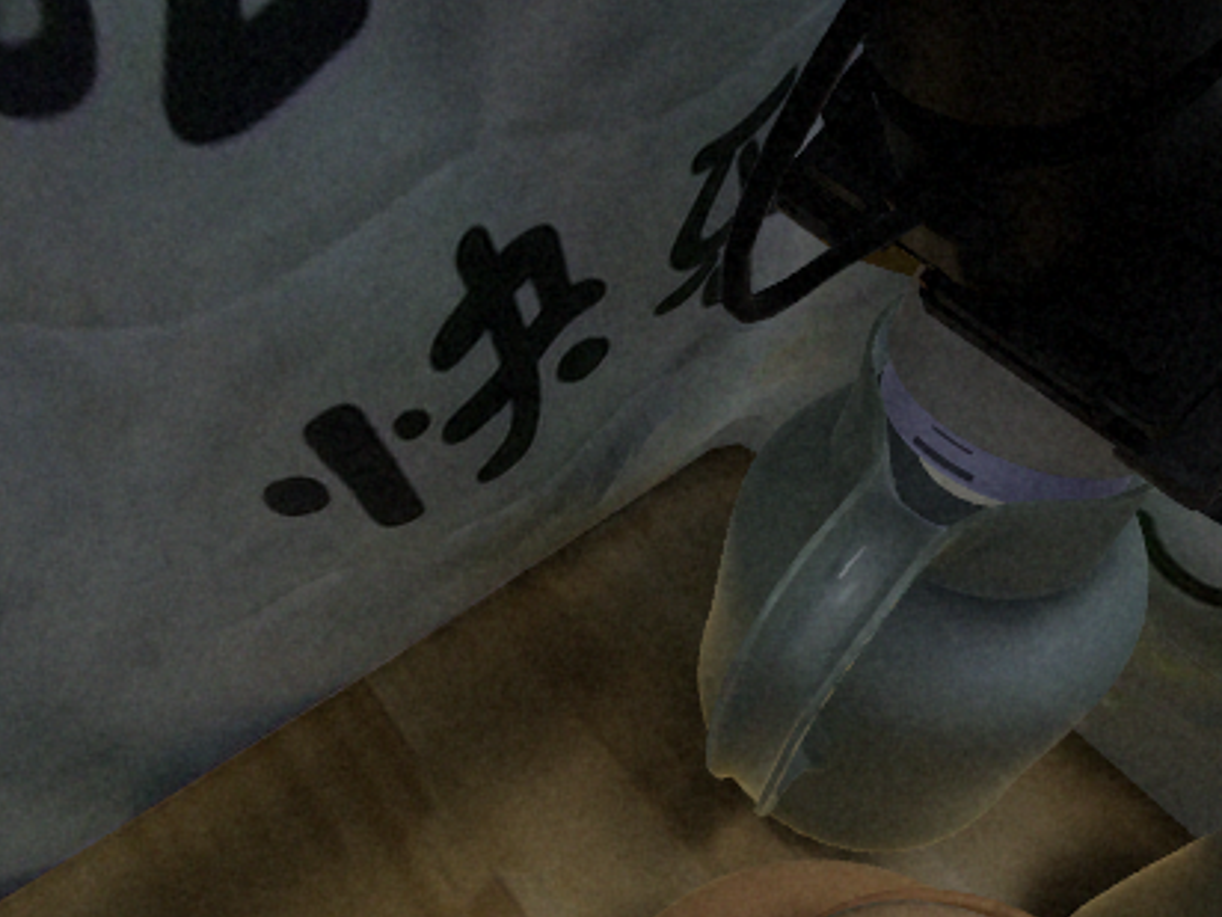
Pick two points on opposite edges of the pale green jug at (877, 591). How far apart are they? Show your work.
Real size ≈ 13.8 cm
Edge pixels: (741, 487), (1067, 735)
Size in pixels = √((1067 - 741)² + (735 - 487)²) = 410 px
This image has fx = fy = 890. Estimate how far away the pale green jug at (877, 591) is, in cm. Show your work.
Depth = focal length · real size / size in pixels = 890 · 13.8 / 410 = 30.0 cm
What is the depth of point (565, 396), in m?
0.36
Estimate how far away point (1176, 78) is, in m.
0.13
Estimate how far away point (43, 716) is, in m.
0.33
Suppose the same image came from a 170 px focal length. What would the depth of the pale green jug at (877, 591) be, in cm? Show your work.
Depth = focal length · real size / size in pixels = 170 · 13.8 / 410 = 5.7 cm
